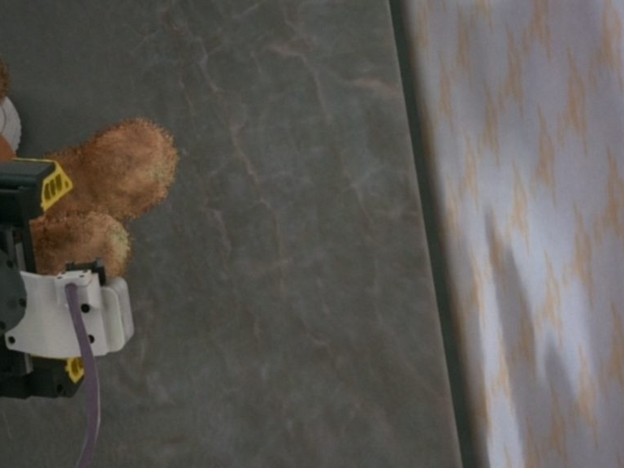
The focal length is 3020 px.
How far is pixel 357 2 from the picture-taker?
2.295 metres

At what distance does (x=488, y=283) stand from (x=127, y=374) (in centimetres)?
29.2

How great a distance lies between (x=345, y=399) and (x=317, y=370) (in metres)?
0.030

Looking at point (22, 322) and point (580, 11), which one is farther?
point (22, 322)

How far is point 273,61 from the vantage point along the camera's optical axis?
7.483 feet

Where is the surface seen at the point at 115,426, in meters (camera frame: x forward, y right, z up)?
(2.212, -0.144, -0.141)

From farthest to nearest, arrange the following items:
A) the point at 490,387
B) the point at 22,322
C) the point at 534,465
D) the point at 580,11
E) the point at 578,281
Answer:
the point at 490,387 → the point at 534,465 → the point at 22,322 → the point at 578,281 → the point at 580,11

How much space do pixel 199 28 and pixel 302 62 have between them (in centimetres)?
8.2

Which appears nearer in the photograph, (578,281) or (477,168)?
(578,281)

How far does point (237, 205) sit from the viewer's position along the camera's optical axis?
88.75 inches

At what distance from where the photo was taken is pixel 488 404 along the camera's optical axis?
2.186 m

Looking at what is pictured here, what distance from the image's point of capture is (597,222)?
165.8 centimetres

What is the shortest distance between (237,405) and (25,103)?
0.913 ft

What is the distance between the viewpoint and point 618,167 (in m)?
1.578

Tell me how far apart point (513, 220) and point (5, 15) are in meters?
0.508

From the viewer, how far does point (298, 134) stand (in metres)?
2.269

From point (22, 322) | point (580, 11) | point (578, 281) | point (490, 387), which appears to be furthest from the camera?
point (490, 387)

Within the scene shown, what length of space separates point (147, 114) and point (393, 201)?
0.196 m

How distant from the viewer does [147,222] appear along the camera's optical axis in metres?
2.247

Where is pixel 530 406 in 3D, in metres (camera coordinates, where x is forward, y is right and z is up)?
(1.985, 0.144, -0.113)

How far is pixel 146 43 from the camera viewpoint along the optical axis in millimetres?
2278

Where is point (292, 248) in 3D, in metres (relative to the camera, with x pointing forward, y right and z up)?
(2.250, -0.014, -0.011)

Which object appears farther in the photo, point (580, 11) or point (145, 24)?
point (145, 24)
